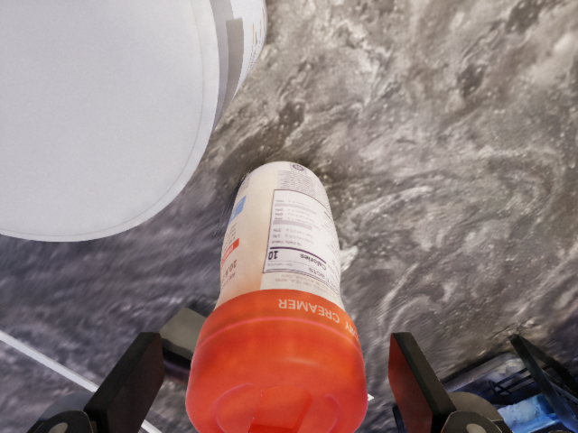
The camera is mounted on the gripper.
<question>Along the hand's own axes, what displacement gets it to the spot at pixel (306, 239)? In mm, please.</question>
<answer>14 right, 28 up, 42 forward</answer>
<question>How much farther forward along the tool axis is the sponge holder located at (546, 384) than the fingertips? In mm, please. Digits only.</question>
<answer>146</answer>
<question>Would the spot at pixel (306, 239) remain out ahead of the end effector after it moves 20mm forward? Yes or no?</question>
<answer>Yes</answer>
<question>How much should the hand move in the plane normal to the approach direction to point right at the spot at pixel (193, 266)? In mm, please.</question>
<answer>86 left, 42 down</answer>
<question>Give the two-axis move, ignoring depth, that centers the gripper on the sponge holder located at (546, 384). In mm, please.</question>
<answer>253 right, 154 down</answer>
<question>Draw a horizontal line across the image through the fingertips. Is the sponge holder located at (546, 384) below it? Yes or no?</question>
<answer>Yes</answer>
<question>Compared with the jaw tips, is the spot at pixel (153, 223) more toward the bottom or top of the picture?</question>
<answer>Top</answer>
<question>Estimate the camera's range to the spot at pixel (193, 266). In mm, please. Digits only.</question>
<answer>310</answer>
